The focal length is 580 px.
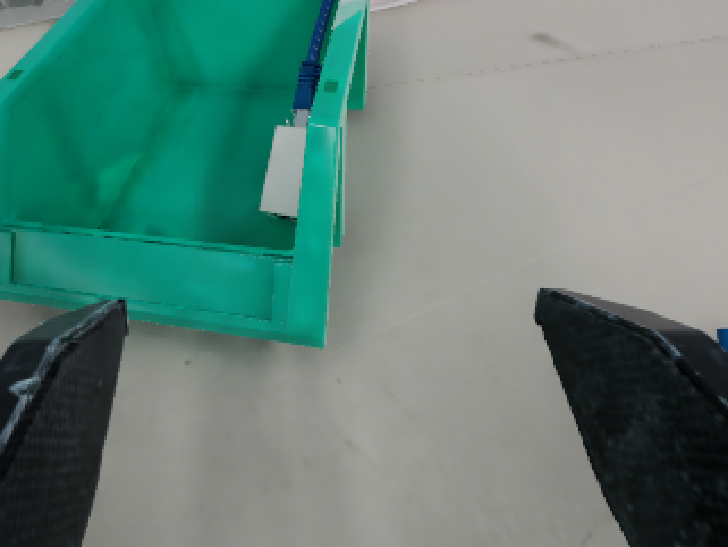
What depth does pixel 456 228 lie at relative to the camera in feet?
0.792

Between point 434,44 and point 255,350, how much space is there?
21.3 centimetres

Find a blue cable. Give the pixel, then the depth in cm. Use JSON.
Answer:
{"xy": [302, 101], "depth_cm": 22.2}

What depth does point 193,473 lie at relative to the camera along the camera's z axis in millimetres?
179

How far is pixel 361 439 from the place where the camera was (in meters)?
0.189

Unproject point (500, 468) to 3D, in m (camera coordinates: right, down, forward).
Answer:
(0.035, 0.052, 0.187)

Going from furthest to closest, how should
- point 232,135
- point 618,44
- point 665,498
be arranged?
point 618,44, point 232,135, point 665,498

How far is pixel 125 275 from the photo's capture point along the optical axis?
175 millimetres

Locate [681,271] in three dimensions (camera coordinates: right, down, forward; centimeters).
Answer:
(10.7, -0.4, 23.2)

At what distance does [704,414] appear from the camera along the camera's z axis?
7.3 cm

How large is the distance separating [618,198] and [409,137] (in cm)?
8.7

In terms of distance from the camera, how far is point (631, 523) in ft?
0.291

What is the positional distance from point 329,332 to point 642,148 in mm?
162

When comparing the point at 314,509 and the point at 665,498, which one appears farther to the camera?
the point at 314,509

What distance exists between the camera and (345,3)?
20.2cm

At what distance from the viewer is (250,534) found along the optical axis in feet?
0.561

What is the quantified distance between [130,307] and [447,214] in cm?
13.2

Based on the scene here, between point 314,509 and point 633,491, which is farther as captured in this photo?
point 314,509
